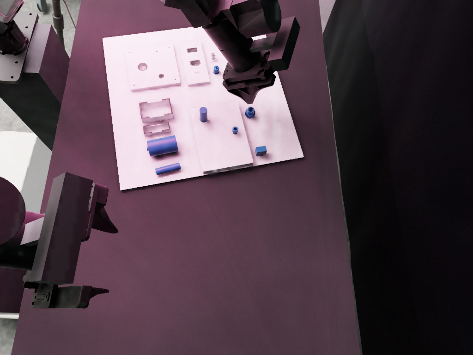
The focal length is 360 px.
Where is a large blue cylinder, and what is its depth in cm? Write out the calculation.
Location: (160, 143)
Edges: (146, 149), (176, 142)
Size in the image = sqrt((176 - 146)**2 + (149 - 142)**2) = 31 px
Actual size ~ 6.2 cm
Distance = focal length * actual size / size in the image = 360 * 6.2 / 31 = 72.0 cm
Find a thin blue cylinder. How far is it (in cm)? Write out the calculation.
Location: (157, 170)
Edges: (155, 172), (180, 165)
Size in the image = sqrt((180 - 155)**2 + (172 - 165)**2) = 26 px
Actual size ~ 5.0 cm
Distance = focal length * actual size / size in the image = 360 * 5.0 / 26 = 69.2 cm
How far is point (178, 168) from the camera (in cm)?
72.8
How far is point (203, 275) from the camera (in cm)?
67.3
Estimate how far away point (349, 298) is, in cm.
67.6
